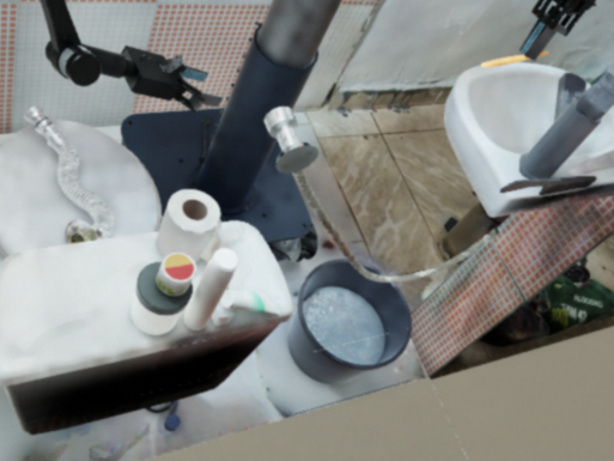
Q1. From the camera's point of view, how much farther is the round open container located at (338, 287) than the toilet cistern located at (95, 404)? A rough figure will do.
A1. My estimate is 3 feet.

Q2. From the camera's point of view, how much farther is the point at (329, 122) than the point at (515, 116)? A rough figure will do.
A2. My estimate is 4 feet.

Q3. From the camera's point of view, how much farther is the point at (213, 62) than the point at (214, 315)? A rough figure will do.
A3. My estimate is 4 feet.

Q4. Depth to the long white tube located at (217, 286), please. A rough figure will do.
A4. The camera is 4 feet from the long white tube located at (217, 286).

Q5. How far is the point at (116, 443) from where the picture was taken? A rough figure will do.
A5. 6 feet, roughly.

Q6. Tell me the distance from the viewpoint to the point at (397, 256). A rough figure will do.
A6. Close to 9 feet.

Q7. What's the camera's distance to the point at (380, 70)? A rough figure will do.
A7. 9 feet from the camera.

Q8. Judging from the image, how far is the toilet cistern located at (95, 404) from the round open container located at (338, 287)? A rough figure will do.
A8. That's roughly 3 feet.

